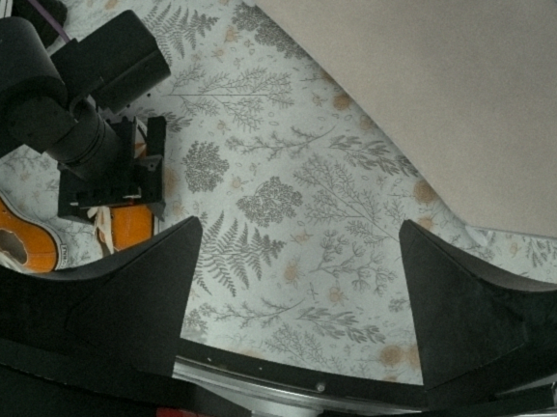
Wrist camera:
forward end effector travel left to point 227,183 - 18 cm
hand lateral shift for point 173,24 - left by 18 cm
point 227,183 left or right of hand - left
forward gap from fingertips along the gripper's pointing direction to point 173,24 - 36 cm
